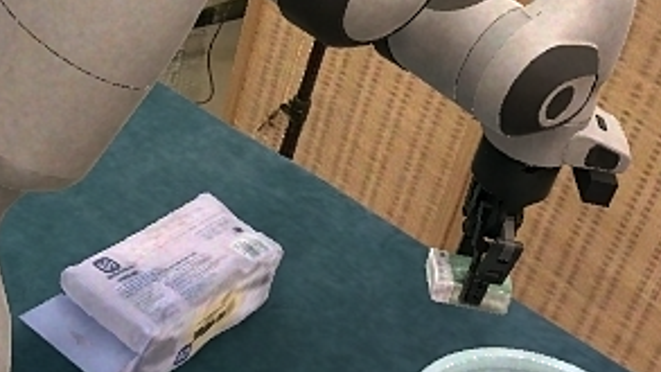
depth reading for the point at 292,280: 1.58 m.
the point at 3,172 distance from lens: 0.84 m.
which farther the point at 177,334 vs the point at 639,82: The point at 639,82.
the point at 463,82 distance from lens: 1.20 m.
